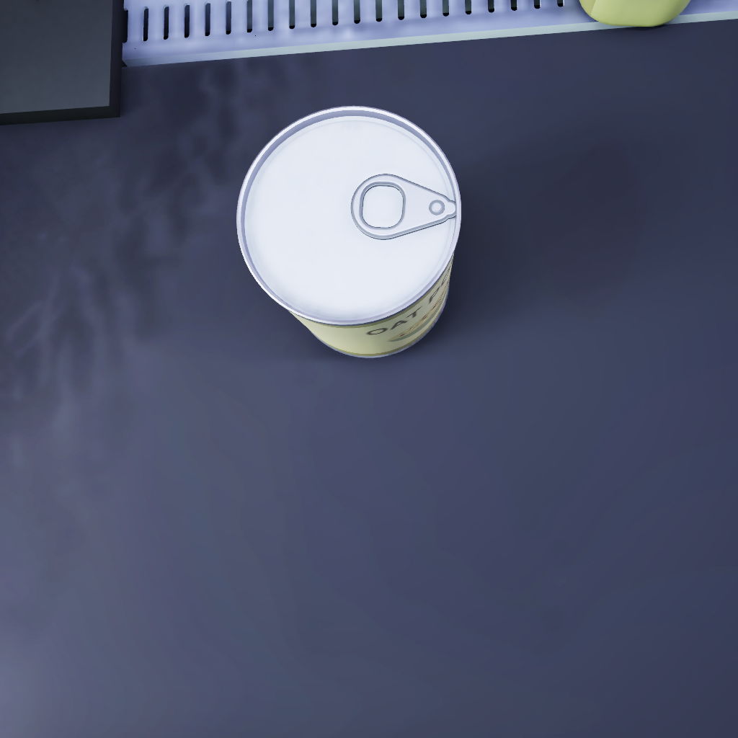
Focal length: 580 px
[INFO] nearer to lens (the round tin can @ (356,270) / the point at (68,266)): The round tin can @ (356,270)
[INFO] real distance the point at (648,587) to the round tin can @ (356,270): 7 inches
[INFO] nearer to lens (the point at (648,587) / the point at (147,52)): The point at (648,587)
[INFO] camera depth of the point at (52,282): 11 inches
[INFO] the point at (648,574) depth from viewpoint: 10 inches
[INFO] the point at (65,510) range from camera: 11 inches
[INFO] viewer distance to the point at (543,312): 10 inches
